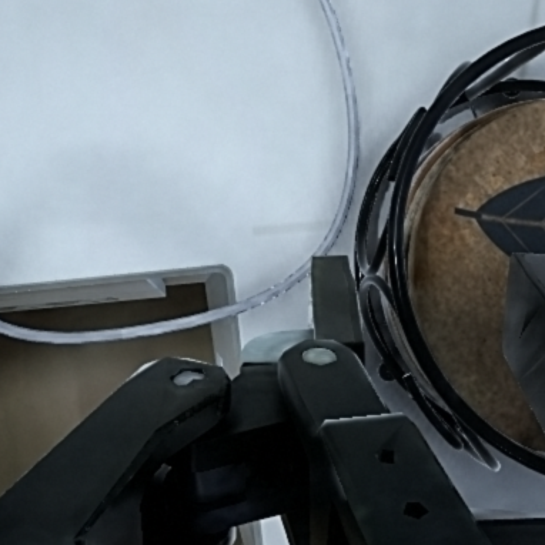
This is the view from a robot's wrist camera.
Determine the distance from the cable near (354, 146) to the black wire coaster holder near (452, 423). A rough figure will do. approx 3 inches
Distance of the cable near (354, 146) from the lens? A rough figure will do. Somewhere near 11 inches.
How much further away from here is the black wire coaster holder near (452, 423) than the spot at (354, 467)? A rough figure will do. The gap is 7 inches.
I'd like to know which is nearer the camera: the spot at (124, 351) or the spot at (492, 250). The spot at (492, 250), I think.
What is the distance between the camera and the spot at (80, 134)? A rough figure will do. Close to 10 inches.
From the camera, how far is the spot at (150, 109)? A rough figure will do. 11 inches.
